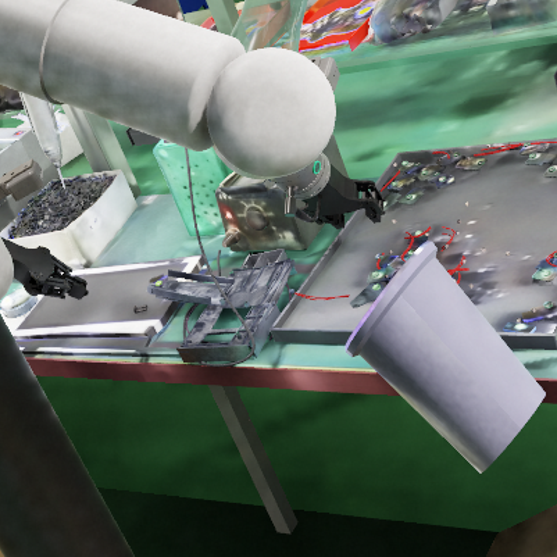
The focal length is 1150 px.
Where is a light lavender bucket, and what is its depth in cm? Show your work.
Location: (397, 335)
Opposite edges: (382, 290), (527, 422)
Size in pixels = √((527 - 382)² + (422 - 290)²) = 196 px
Physical size ≈ 18.0 cm
Depth = focal length · physical size / size in pixels = 1150 · 18.0 / 196 = 105.6 cm
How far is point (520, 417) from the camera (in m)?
1.028
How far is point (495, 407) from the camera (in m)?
1.026
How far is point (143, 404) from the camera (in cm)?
266.6
